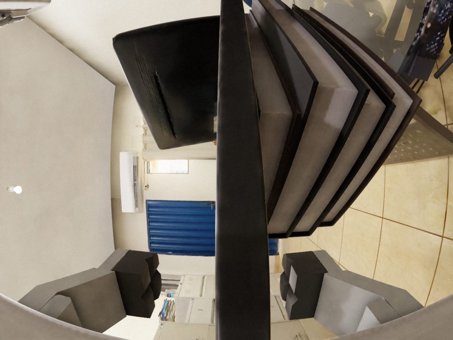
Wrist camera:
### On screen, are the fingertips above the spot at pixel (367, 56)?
no

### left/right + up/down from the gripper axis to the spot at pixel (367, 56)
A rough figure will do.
right: 15 cm / up: 14 cm

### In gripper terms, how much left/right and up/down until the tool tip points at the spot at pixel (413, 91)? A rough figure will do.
right: 15 cm / up: 9 cm

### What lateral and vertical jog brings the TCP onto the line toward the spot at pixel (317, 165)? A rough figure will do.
right: 7 cm / up: 3 cm

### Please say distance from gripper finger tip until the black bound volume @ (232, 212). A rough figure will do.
roughly 2 cm

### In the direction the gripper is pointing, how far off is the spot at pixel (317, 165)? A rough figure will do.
roughly 10 cm

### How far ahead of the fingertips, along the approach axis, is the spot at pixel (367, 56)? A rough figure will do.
roughly 13 cm

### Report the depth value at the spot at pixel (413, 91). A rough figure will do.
roughly 14 cm

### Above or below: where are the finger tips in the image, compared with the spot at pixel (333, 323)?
above

